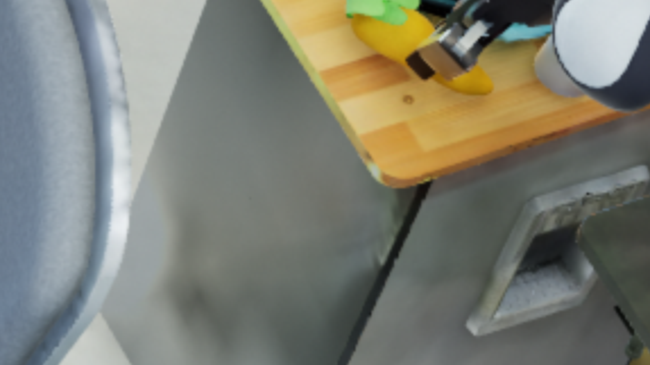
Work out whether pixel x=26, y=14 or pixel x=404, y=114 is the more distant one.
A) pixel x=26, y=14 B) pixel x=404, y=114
B)
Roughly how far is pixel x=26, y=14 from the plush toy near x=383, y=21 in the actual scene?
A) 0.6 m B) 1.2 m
A)
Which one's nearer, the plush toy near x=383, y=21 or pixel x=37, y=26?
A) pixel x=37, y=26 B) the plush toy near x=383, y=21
A)
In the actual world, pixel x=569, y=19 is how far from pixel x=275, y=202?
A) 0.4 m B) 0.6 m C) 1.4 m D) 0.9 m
B)
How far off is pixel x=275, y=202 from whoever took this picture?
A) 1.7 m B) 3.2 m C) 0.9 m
B)
